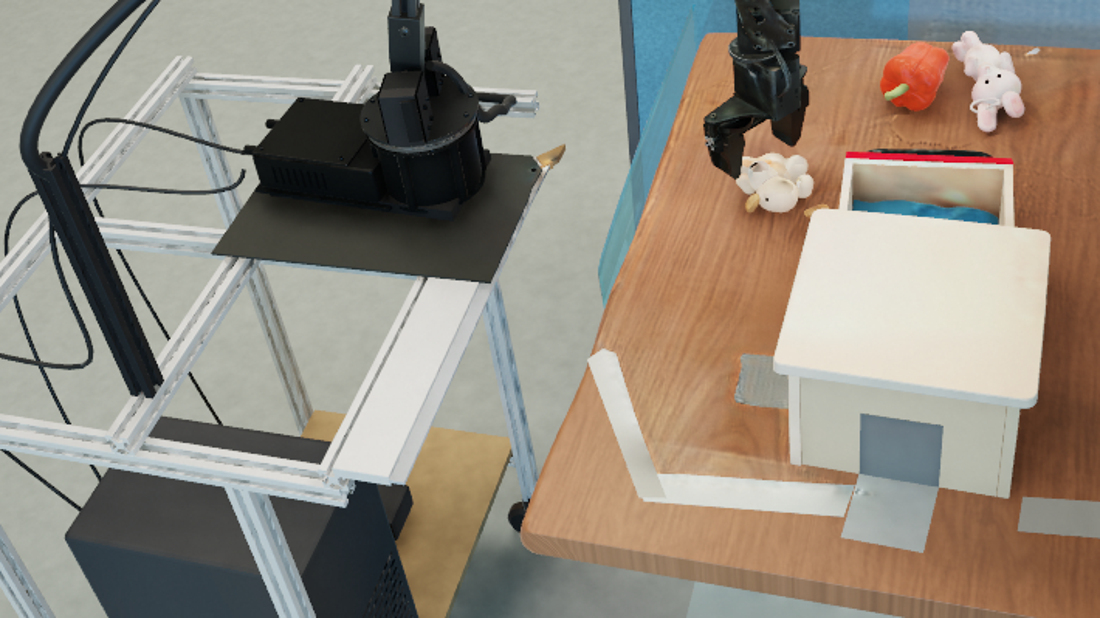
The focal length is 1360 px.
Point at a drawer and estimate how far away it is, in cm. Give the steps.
Location: (978, 169)
Endpoints: (842, 173), (1013, 190)
Size in pixels = √((1013 − 842)² + (190 − 173)²) = 172 px
True size ≈ 11.5 cm
Distance from the camera = focal length × true size ÷ size in pixels = 1360 × 11.5 ÷ 172 = 90.9 cm
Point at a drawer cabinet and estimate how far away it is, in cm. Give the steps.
Location: (983, 299)
Endpoints: (779, 335), (1041, 366)
Size in pixels = √((1041 − 779)² + (366 − 335)²) = 264 px
True size ≈ 15.1 cm
Distance from the camera = focal length × true size ÷ size in pixels = 1360 × 15.1 ÷ 264 = 77.8 cm
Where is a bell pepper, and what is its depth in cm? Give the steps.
Location: (917, 81)
Endpoints: (902, 106), (924, 41)
Size in pixels = √((924 − 902)² + (106 − 41)²) = 69 px
True size ≈ 6.2 cm
Distance from the camera = focal length × true size ÷ size in pixels = 1360 × 6.2 ÷ 69 = 122.2 cm
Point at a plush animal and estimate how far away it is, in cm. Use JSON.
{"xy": [986, 59], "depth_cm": 116.6}
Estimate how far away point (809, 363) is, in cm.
82.4
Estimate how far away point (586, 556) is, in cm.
88.2
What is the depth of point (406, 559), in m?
1.564
